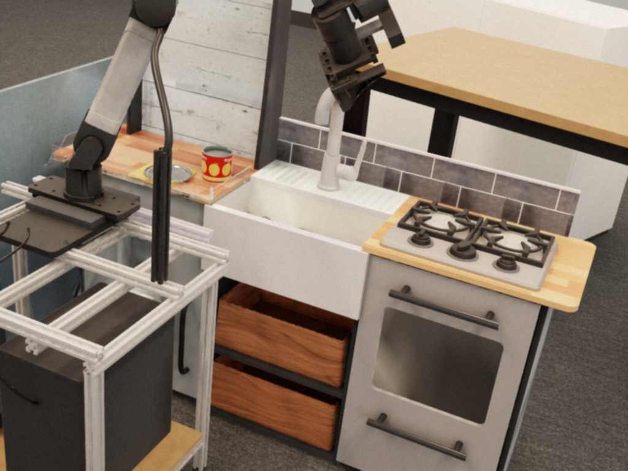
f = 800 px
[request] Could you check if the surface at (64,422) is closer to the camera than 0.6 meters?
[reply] No
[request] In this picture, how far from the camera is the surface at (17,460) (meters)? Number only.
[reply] 1.27
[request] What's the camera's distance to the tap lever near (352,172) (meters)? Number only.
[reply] 1.61
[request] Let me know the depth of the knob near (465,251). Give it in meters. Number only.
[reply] 1.40
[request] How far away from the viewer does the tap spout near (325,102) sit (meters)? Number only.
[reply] 1.51
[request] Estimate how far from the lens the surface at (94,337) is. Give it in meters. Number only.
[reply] 1.24
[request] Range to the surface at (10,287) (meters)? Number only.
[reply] 1.22
